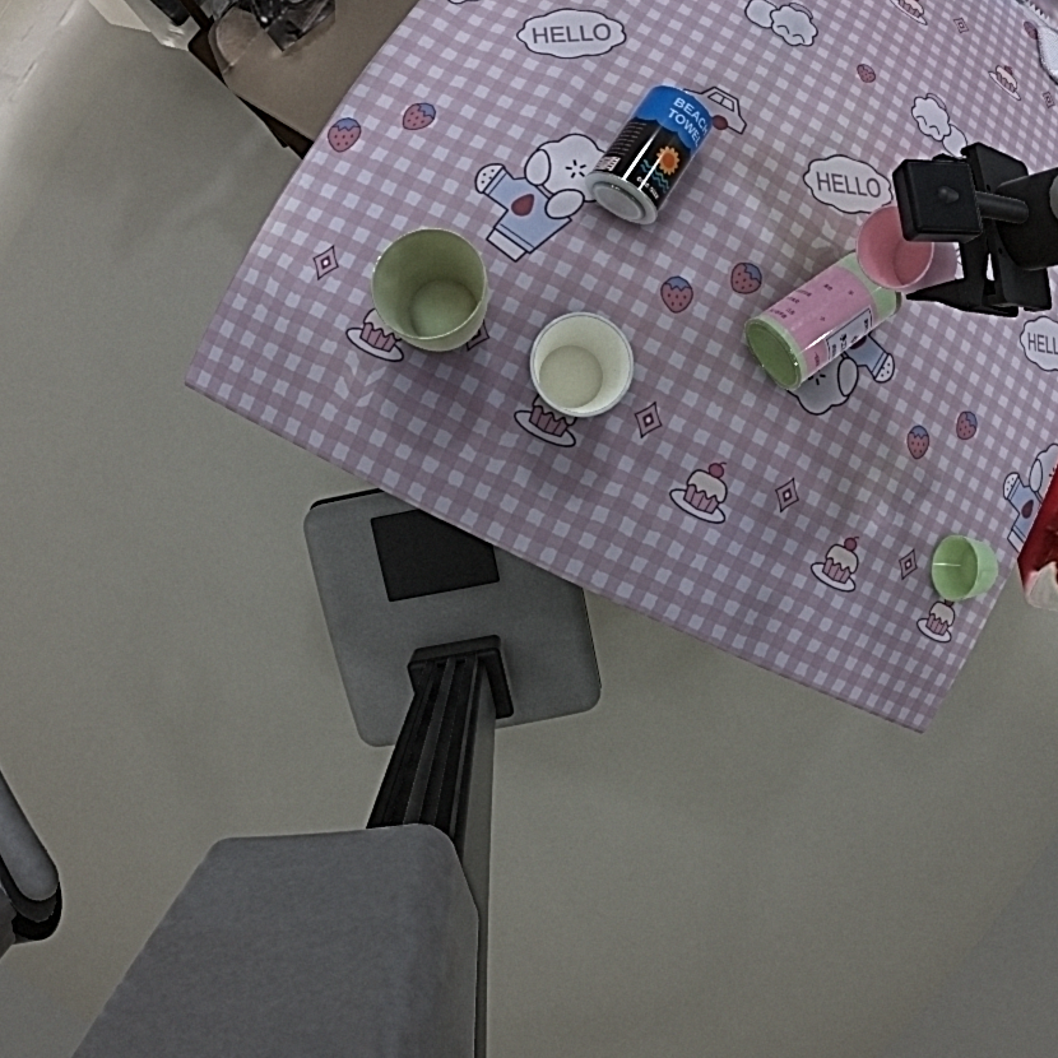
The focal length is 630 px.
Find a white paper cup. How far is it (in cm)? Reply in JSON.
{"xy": [580, 365], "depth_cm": 52.1}
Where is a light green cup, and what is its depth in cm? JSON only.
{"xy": [959, 564], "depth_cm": 57.4}
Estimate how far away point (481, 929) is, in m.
0.45
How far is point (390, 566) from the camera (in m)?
1.05
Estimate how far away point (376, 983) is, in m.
0.20
